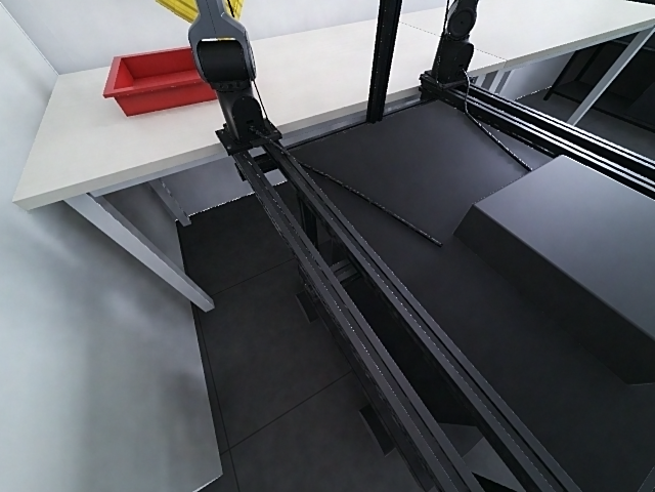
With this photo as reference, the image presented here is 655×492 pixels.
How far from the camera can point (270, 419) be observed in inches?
33.70

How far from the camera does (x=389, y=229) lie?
15.94 inches

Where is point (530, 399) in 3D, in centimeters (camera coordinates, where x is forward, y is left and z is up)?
(26.2, -22.6, -17.1)

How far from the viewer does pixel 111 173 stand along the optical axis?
1.624ft

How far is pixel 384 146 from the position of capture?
54.7 centimetres

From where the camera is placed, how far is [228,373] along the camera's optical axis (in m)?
0.944

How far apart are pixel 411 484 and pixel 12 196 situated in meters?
1.268

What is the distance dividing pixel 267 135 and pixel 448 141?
417 millimetres

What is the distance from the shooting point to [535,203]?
13.34 inches

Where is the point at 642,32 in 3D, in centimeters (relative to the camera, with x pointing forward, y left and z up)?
(125.6, -168.0, 113.9)

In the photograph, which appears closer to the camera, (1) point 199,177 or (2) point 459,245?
(2) point 459,245

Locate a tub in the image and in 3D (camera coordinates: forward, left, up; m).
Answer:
(161, 75), at (0.783, 0.553, 0.567)

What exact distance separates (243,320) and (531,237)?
1059 mm

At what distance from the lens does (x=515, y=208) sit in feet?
1.095

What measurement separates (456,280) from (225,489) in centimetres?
98.2

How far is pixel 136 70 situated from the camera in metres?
0.752

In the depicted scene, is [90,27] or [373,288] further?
[90,27]

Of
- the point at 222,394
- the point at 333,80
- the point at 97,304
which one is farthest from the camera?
the point at 222,394
